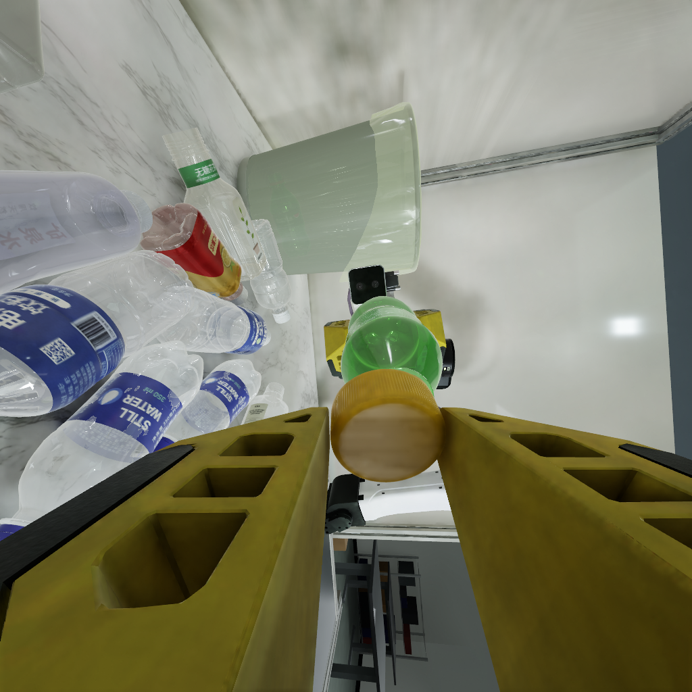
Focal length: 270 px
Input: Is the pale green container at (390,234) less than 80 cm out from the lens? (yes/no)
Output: yes
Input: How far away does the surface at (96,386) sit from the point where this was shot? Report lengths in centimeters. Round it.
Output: Estimated at 21 cm.
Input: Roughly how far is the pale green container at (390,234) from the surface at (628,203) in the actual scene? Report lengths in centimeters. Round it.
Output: ~77 cm
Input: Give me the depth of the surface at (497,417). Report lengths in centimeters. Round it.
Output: Depth: 6 cm.
